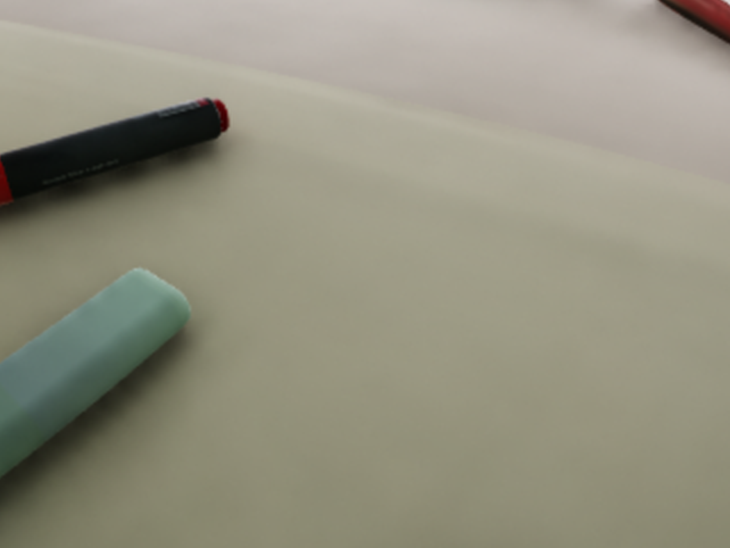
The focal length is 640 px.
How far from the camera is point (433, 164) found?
25.6 cm

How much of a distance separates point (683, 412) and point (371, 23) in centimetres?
27.3

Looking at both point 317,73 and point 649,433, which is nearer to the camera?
point 649,433

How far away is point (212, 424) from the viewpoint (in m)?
0.16

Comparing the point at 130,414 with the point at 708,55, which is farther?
the point at 708,55

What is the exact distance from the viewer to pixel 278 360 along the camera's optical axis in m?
0.18

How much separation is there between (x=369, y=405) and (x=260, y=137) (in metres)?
0.14

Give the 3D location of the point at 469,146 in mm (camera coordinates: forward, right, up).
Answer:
(267, 45, 52)

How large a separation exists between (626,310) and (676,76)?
7.89 inches

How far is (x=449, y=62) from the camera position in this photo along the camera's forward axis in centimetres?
32.3

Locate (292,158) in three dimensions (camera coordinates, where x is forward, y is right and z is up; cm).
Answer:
(25.2, -2.9, 4.6)

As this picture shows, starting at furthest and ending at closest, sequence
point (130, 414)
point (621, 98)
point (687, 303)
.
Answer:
point (621, 98) → point (687, 303) → point (130, 414)

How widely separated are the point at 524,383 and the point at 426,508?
0.05m

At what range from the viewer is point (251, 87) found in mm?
292

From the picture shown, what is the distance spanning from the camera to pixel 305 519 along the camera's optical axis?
0.487 feet

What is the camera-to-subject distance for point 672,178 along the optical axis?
0.856ft

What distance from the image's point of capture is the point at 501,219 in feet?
0.77
